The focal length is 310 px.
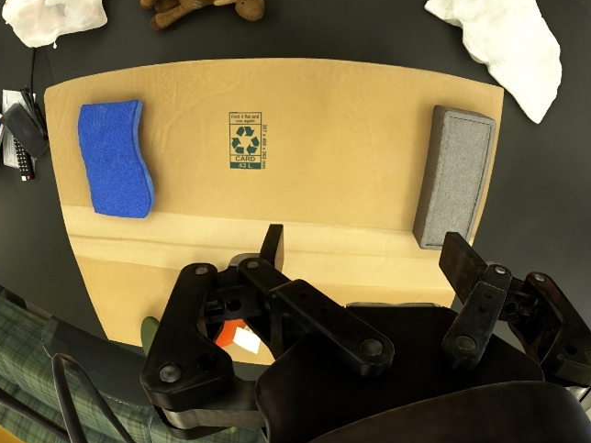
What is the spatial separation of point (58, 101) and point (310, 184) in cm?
28.1

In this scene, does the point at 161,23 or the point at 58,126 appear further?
the point at 161,23

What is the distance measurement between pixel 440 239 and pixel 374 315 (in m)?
0.201

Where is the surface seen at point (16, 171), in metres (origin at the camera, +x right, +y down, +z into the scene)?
(-0.703, -0.129, 0.565)

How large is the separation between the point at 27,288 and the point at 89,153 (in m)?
0.859

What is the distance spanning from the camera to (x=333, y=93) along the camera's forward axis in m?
0.243

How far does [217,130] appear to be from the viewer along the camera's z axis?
0.859ft

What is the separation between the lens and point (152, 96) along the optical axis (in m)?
0.250

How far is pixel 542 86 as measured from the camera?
417mm

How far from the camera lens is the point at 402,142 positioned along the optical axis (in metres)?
0.256

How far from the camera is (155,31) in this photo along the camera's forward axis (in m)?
0.443

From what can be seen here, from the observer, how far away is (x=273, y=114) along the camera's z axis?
25.4cm

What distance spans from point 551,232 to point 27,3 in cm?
116.3

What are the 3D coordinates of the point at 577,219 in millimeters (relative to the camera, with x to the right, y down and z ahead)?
(676, -9, 540)

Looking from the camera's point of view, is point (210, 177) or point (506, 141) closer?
point (210, 177)

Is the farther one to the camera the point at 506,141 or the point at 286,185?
the point at 506,141

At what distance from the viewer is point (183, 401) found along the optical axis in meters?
0.064

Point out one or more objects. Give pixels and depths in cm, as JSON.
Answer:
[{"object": "black remote control", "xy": [25, 163], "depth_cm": 53.6}, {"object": "grey block", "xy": [452, 160], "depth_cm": 23.3}, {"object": "blue sponge", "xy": [110, 139], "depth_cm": 25.0}, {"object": "white plastic bag", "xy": [34, 8], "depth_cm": 32.5}]
